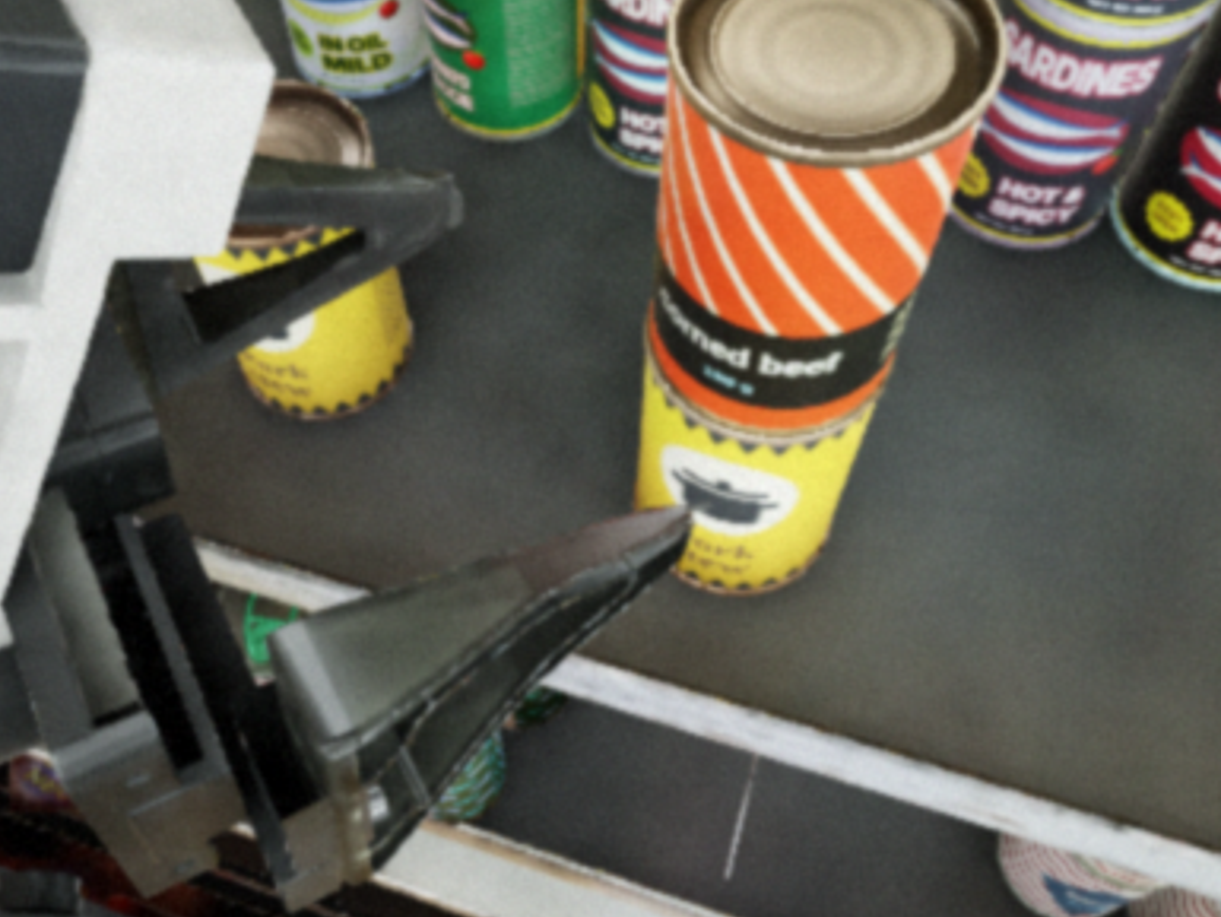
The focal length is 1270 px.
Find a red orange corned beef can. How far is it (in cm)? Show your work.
Pixel: (810, 223)
Endpoints: (663, 123), (938, 228)
Size in pixels = √((938 − 663)² + (228 − 123)²) = 294 px
Actual size ≈ 5.0 cm
Distance from the camera = focal length × actual size / size in pixels = 1270 × 5.0 / 294 = 21.6 cm
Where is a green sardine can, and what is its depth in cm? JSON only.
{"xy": [528, 71], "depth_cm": 40.3}
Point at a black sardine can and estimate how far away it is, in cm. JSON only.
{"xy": [1216, 211], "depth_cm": 35.2}
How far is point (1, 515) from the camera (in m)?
0.154
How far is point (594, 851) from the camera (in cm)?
58.9
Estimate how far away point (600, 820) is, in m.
0.596
